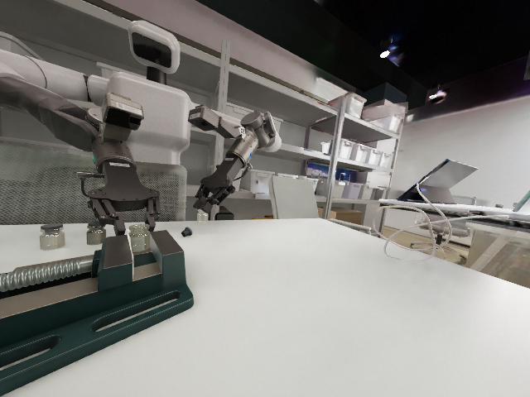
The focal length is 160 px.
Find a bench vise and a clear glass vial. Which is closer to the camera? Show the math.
Bench vise: pixel (68, 303), depth ≈ 11.5 cm
Clear glass vial: pixel (52, 241), depth ≈ 22.1 cm
Comparison: 11.5 < 22.1
Closer: bench vise
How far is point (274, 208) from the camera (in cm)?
78.6
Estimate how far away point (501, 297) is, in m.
0.22
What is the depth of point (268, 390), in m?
0.10
